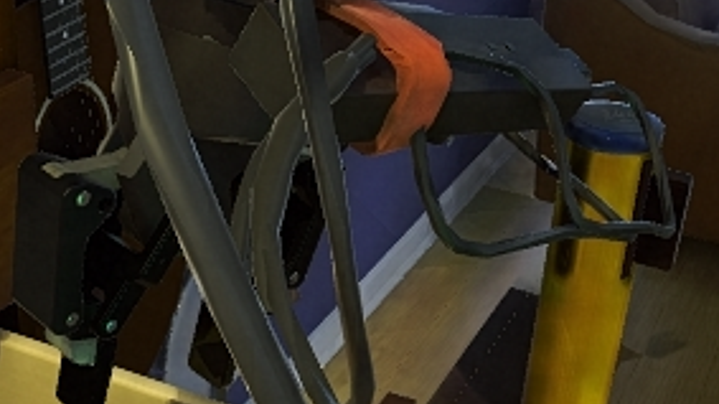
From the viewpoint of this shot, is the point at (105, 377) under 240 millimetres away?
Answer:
nope
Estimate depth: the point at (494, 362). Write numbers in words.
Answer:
two thousand four hundred fifty-four millimetres
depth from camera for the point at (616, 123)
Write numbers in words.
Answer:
eight hundred twenty-seven millimetres
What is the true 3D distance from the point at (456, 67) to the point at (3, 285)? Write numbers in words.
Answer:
three hundred sixty-two millimetres
